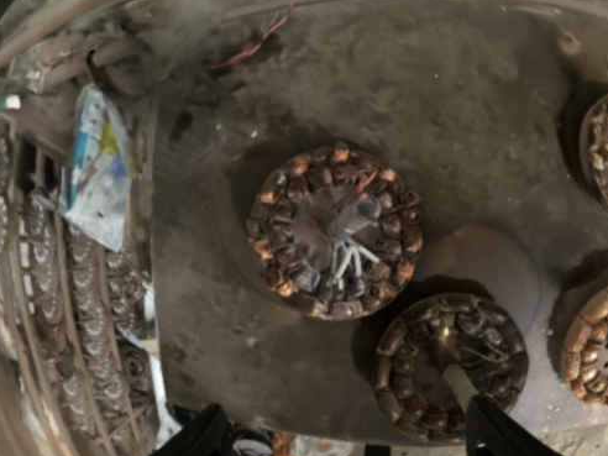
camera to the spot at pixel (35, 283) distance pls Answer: about 79.7 cm
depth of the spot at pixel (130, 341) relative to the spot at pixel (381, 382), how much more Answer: about 83.9 cm
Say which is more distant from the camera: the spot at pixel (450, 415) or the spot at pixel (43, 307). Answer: the spot at pixel (43, 307)
